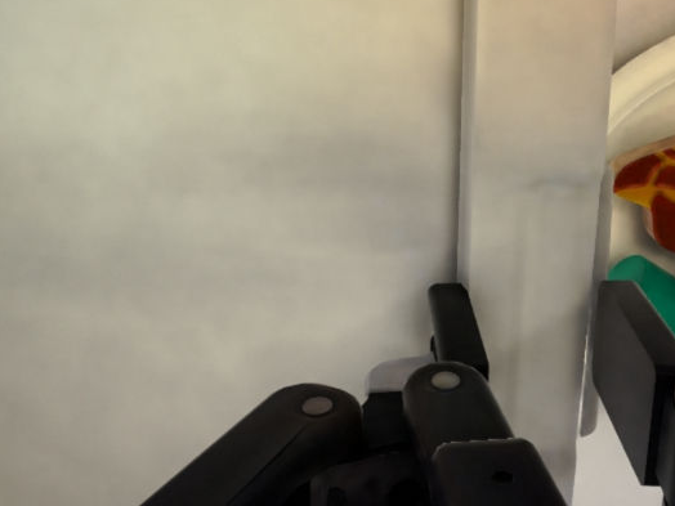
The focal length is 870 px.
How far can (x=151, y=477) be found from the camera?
0.603 feet

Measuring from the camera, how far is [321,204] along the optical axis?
6.32 inches

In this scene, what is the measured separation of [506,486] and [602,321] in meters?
0.08

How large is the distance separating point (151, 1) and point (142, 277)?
5.1cm

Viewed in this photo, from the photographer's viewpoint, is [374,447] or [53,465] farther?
[53,465]

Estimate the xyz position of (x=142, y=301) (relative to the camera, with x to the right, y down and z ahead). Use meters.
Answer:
(-0.038, 0.009, 0.169)

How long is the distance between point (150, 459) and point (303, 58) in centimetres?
8.9

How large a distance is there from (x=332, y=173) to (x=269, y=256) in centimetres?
2.0

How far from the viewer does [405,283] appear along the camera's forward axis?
0.544 feet

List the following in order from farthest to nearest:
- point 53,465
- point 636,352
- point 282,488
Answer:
point 53,465 → point 636,352 → point 282,488

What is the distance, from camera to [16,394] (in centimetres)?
17.7

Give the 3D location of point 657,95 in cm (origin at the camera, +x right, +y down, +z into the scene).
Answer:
(10.6, -5.2, 28.6)

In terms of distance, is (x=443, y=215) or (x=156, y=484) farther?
(x=156, y=484)

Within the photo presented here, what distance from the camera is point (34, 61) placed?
0.501 feet

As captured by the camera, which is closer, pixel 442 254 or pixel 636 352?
pixel 636 352

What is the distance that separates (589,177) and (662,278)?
158mm

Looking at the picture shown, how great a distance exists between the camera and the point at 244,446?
0.360 ft

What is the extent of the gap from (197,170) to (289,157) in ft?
0.06

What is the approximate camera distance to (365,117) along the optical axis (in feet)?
0.51

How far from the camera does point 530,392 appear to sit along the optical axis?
0.17m

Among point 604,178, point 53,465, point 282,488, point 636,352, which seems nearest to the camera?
point 282,488

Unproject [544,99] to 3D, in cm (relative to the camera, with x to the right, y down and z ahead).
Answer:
(3.5, -2.6, 14.5)

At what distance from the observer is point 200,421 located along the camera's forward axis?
0.585 feet
